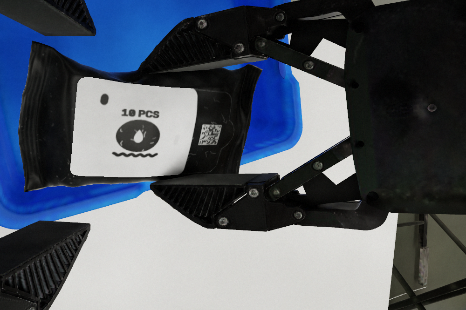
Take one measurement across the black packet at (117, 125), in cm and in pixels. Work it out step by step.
Actual size ≈ 12.9 cm
Edges: (20, 115), (246, 140)
Apparent size = √((246 − 20)² + (140 − 115)²) = 227 px
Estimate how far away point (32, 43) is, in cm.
16.6
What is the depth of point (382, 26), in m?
0.13
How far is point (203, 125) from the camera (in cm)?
21.0
